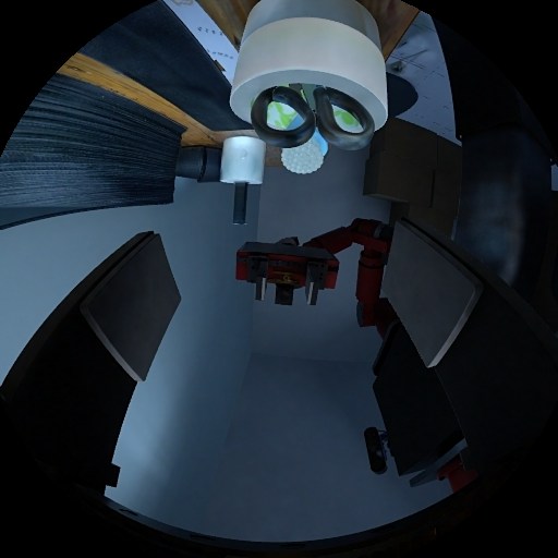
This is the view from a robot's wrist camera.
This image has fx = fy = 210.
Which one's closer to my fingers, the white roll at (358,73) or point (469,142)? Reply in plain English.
It would be the white roll at (358,73).
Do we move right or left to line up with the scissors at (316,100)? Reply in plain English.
Pretty sure it's right.
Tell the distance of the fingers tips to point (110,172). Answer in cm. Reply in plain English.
Point (110,172) is 29.1 cm away.
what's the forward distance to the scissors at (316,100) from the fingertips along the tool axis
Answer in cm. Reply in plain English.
6.1 cm.
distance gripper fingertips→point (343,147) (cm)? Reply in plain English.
6.0 cm, roughly.
